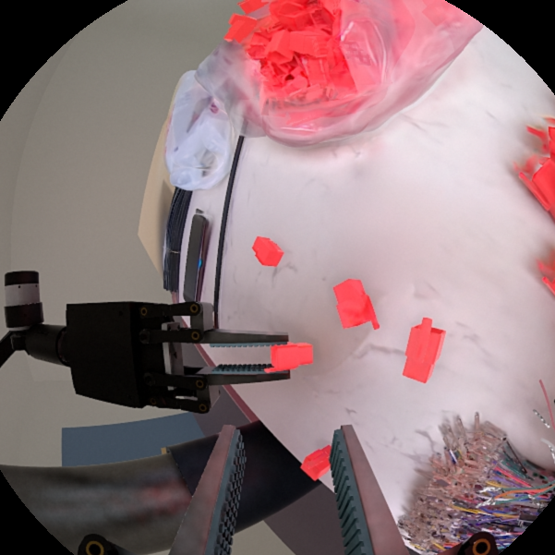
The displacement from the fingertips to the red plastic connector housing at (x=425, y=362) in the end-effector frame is 73 mm to the right, 25 mm up and 26 mm forward.
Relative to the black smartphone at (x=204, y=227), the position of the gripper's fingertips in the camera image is lower.
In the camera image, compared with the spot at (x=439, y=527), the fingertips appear higher.
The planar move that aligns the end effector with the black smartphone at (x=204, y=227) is 130 mm to the left and 110 mm up.
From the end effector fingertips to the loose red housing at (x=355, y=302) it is 91 mm.
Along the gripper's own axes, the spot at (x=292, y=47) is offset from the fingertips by 4 mm to the right, 240 mm up and 73 mm forward.
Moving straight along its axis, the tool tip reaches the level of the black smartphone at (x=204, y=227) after 288 mm.
